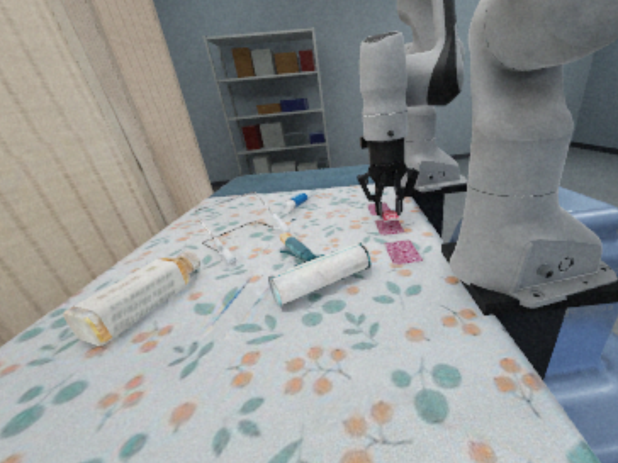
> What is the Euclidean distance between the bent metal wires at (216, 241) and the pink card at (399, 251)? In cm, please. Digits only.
37.2
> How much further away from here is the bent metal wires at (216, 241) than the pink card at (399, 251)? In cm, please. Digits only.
9.0
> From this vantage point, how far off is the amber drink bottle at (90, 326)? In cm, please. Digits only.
41.8
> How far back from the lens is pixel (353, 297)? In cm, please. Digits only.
42.1
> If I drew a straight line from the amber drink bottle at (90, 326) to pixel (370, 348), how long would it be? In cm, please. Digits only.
37.0
